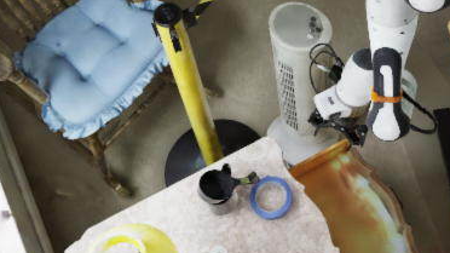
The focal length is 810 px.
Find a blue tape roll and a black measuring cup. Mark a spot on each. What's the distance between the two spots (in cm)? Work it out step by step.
Blue tape roll: at (272, 216), depth ~ 203.7 cm
Black measuring cup: at (208, 185), depth ~ 200.9 cm
Gap in the image plane ~ 17.8 cm
Depth gap = 203.7 - 200.9 = 2.8 cm
Total distance = sqrt(gap in the image plane**2 + depth gap**2) = sqrt(17.8**2 + 2.8**2) = 18.0 cm
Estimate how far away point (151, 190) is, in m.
2.673
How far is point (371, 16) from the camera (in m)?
1.685
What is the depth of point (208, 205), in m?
2.006
